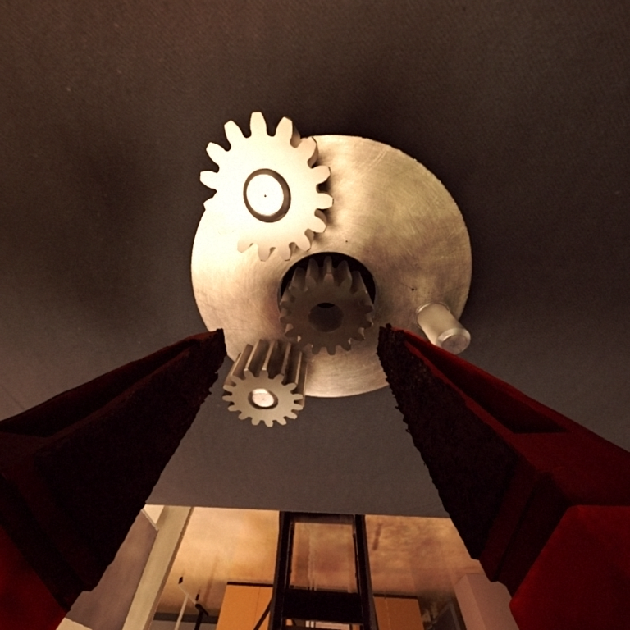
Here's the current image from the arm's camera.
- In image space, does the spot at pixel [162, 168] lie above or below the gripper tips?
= above
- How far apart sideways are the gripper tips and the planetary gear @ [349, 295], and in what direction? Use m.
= right: 0.020
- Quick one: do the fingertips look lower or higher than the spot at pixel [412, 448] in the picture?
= higher
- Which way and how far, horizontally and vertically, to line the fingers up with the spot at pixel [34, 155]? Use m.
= left: 0.115 / up: 0.073
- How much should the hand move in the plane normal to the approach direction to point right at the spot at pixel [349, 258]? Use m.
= right: 0.022 / up: 0.030
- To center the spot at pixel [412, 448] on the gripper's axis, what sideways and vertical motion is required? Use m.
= right: 0.083 / down: 0.122
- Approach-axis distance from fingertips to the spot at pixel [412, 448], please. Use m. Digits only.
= 0.063
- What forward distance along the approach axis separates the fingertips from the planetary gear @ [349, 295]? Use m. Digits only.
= 0.017
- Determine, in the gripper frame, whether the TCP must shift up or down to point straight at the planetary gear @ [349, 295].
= up
